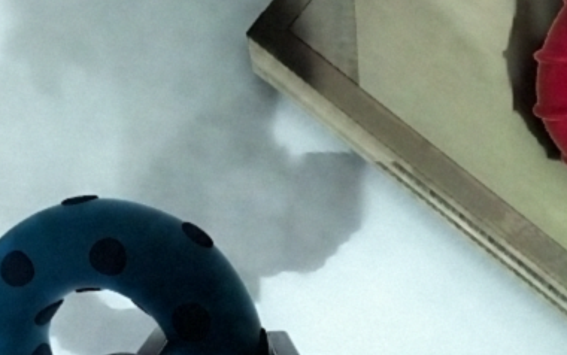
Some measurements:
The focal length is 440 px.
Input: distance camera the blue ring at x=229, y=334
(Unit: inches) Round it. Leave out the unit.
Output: 4
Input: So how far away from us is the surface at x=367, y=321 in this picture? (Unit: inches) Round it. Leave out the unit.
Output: 8
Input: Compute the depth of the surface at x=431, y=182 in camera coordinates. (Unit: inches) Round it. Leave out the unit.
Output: 5
